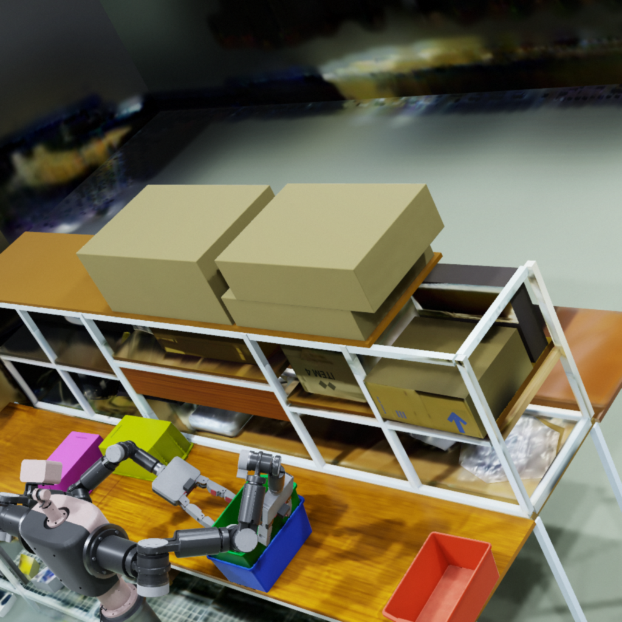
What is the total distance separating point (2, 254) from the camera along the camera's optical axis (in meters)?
5.36

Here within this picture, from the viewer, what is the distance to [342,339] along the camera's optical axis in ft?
12.21

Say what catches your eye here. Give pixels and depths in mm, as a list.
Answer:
- blue plastic bin [266, 566]: 3971 mm
- red plastic bin [441, 585]: 3702 mm
- carton [333, 228]: 3678 mm

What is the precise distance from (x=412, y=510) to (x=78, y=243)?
1.96 m

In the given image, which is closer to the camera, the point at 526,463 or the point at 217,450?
the point at 526,463

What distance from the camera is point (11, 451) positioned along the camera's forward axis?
5374 mm

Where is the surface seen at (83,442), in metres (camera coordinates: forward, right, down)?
(4.907, -0.922, 0.533)

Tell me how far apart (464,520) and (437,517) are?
0.332 ft

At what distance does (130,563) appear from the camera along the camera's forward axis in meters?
3.54

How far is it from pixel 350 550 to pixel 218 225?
1.16m

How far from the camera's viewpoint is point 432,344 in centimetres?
378.6

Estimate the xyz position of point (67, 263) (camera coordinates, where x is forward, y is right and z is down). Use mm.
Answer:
(4997, -1004, -194)

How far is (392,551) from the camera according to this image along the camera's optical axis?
3906 millimetres

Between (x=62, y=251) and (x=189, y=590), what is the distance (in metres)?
1.60

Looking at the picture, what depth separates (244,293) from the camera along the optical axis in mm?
3864

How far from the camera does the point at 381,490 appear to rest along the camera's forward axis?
416.0cm

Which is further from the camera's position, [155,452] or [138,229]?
[155,452]
